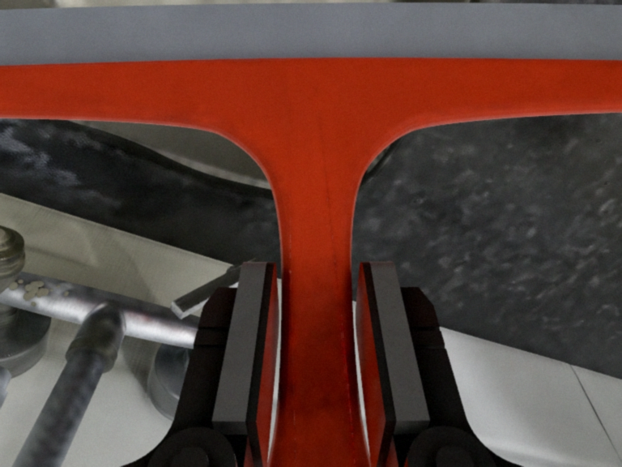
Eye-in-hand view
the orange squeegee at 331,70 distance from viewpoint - 0.113 m
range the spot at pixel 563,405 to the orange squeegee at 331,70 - 0.609 m
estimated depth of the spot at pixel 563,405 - 0.569 m
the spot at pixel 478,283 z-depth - 0.537 m
